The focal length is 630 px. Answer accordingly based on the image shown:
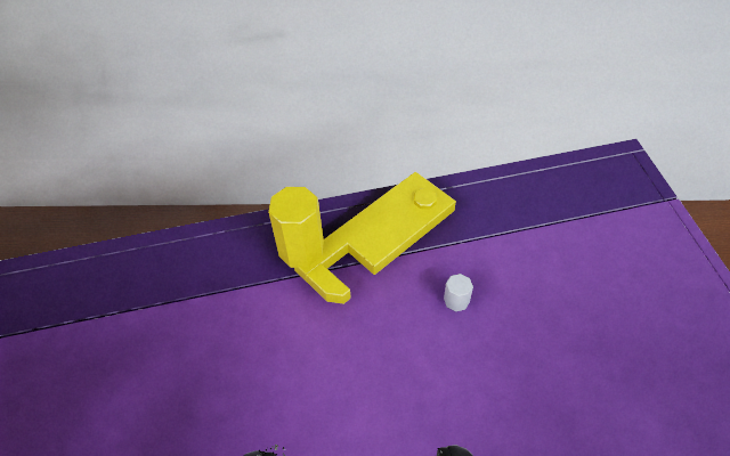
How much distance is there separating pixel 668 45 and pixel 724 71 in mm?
49

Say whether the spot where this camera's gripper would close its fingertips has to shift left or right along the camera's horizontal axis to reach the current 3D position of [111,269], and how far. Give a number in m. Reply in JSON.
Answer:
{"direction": "left", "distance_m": 0.077}

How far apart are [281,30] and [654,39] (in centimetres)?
23.6

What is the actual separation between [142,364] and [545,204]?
0.132 metres

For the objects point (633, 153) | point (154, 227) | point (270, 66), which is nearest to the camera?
point (633, 153)

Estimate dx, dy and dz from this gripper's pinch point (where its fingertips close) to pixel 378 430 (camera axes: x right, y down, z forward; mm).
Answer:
(4, 13, 67)

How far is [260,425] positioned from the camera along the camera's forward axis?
0.162 m

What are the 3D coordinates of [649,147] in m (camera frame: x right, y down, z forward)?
(0.215, -0.061, 0.473)

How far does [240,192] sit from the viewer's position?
519 mm

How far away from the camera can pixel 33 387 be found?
170 millimetres

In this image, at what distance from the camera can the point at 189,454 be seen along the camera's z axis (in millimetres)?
158

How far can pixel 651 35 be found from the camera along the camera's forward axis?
0.394 m

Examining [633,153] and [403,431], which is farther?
[633,153]

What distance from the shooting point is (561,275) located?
18.7 cm

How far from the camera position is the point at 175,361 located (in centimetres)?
17.3

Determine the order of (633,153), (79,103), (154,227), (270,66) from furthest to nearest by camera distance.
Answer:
(154,227) > (79,103) > (270,66) > (633,153)

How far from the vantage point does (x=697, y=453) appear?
0.155 m

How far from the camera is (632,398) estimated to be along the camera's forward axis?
164 millimetres

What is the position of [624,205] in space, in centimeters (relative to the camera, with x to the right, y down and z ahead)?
(8.4, -0.7, 20.3)

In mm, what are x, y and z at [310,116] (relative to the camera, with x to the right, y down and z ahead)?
(-39, -80, 451)

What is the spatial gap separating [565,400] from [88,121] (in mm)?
407

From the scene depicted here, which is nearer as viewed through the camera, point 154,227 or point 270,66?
point 270,66

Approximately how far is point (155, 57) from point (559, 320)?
0.332m

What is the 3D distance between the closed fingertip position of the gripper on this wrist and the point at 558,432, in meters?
0.083

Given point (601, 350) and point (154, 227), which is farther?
point (154, 227)

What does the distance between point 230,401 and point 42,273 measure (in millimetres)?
76
